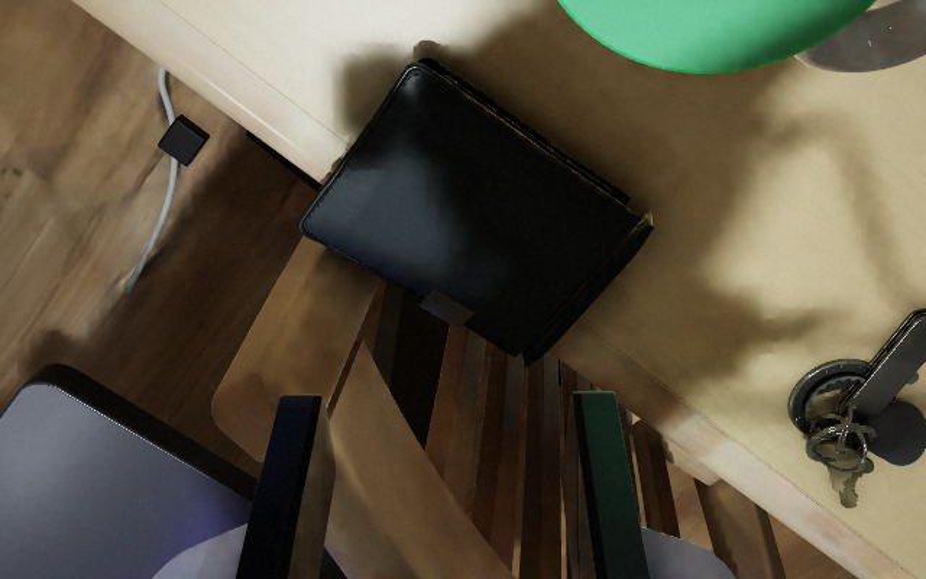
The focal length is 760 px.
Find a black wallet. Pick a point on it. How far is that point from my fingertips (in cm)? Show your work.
Where the fingertips would meet: pixel (447, 425), depth ≈ 12.9 cm
Black wallet: pixel (450, 236), depth ≈ 29.2 cm
Ahead = object depth - fingertip depth = 29.2 - 12.9 = 16.3 cm
Right of the fingertips ≈ -0.2 cm
Down from the fingertips ≈ -4.4 cm
Total distance = √(ahead² + right² + down²) = √(16.3² + (-0.2)² + (-4.4)²) = 16.9 cm
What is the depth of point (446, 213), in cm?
28.7
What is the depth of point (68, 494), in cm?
38.3
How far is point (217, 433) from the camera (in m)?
1.346
